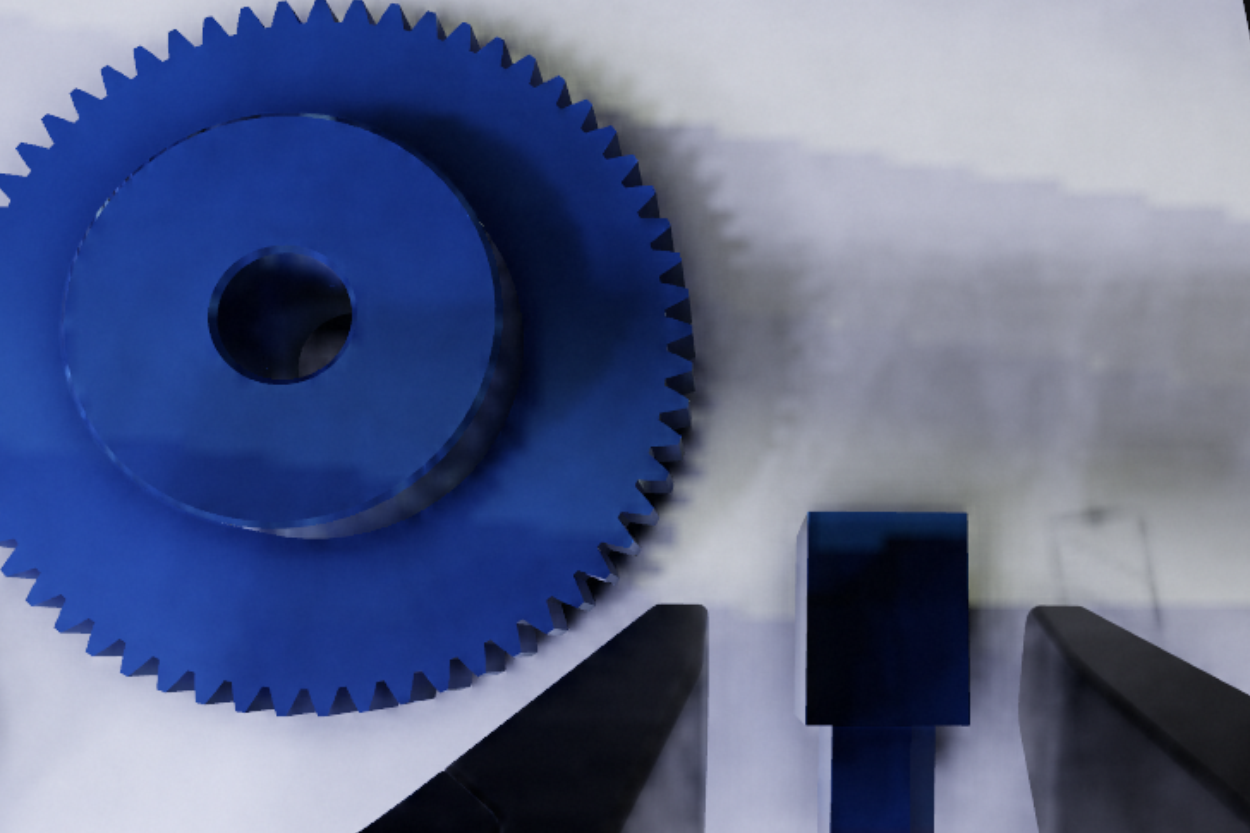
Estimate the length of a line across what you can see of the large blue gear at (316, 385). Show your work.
True span ≈ 6.2 cm
Edge pixels: (277, 3), (351, 712)
Apparent span = √((351 - 277)² + (712 - 3)²) = 713 px
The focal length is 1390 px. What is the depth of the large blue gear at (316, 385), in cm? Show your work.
Distance from the camera = focal length · true span / apparent span = 1390 · 6.2 / 713 = 12.1 cm
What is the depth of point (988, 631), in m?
0.127
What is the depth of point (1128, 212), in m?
0.133
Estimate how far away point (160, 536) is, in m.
0.115
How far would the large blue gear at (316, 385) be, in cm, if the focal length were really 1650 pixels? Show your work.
Distance from the camera = focal length · true span / apparent span = 1650 · 6.2 / 713 = 14.3 cm
